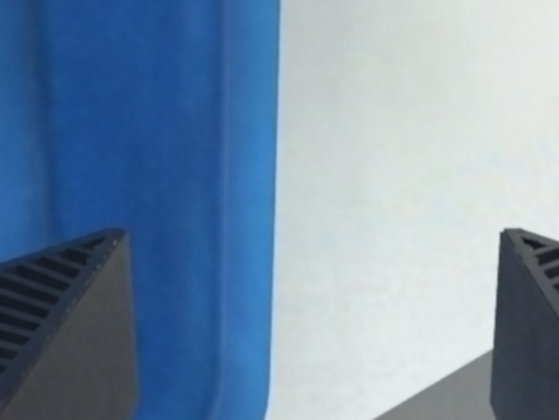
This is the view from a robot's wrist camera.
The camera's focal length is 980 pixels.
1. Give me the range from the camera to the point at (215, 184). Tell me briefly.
Around 172 millimeters.
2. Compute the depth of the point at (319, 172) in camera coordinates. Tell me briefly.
Its depth is about 267 millimeters.
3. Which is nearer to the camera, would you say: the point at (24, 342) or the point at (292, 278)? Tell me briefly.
The point at (24, 342) is in front.
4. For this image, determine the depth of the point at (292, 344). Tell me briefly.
Maybe 277 millimeters.
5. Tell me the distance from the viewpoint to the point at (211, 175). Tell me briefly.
The camera is 173 millimeters from the point at (211, 175).
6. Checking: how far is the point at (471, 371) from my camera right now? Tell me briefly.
Maybe 1284 millimeters.
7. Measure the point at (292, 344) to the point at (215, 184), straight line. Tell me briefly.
115 millimeters or so.
